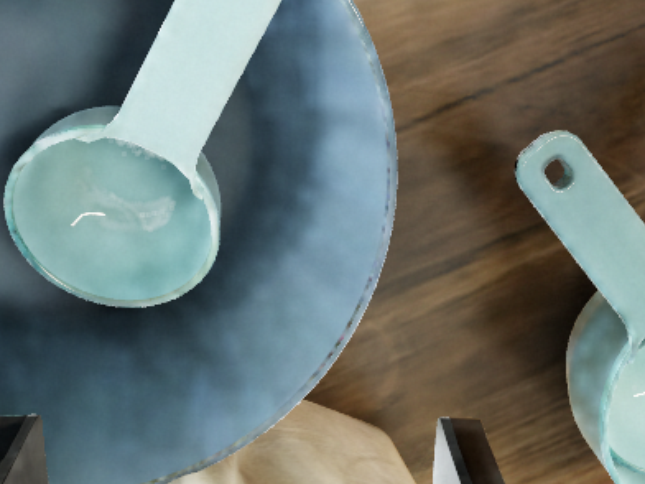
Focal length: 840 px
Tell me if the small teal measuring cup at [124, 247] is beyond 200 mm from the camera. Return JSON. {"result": true}
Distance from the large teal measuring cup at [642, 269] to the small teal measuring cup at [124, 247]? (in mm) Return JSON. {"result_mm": 161}
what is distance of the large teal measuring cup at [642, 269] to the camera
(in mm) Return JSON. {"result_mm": 261}
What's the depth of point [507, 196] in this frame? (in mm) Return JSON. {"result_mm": 304}
